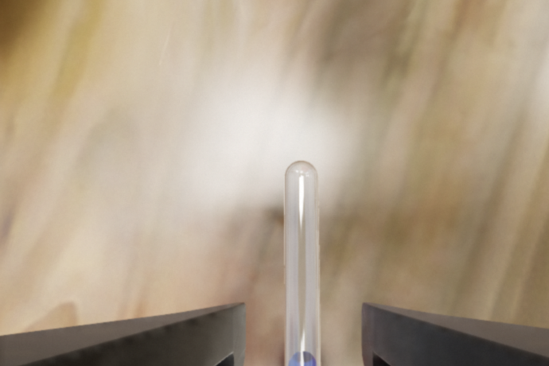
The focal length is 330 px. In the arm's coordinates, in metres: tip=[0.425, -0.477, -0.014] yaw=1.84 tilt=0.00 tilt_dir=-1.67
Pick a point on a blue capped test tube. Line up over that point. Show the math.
Blue capped test tube: pixel (299, 290)
Spot straight below the gripper: (304, 305)
Error right in the picture ≈ -0.002 m
Error up in the picture ≈ 0.005 m
Picture right, in the arm's axes = (cos(yaw), sin(yaw)) = (cos(1.84), sin(1.84)) = (-0.266, 0.964)
Picture up, in the arm's axes = (-sin(yaw), cos(yaw)) = (-0.964, -0.266)
Move = error right × picture right + error up × picture up = -0.002 × (-0.266, 0.964) + 0.005 × (-0.964, -0.266) = (-0.004, -0.003) m
Goal = tip + move = (0.425, -0.477) + (-0.004, -0.003) = (0.421, -0.480) m
Length of the move = √((-0.004)² + (-0.003)²) = 0.005 m
Lined up already (within 0.02 m)? 0.005 < 0.02, so yes
